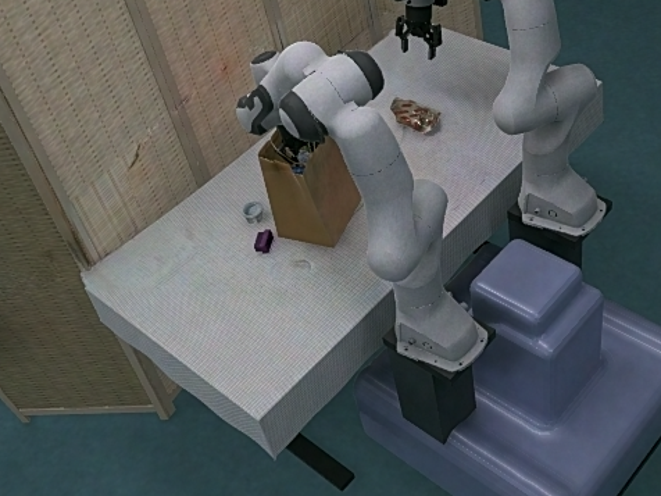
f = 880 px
lens-to-spot at column 526, row 196 distance (m): 2.20
point-to-point distance the spot at column 102, row 210–the spot at column 646, row 413 (m): 1.54
point-to-point distance the spot at column 272, row 339–the spot at column 145, row 109 (m): 0.77
the spot at column 539, row 128 distance to camera (m): 2.11
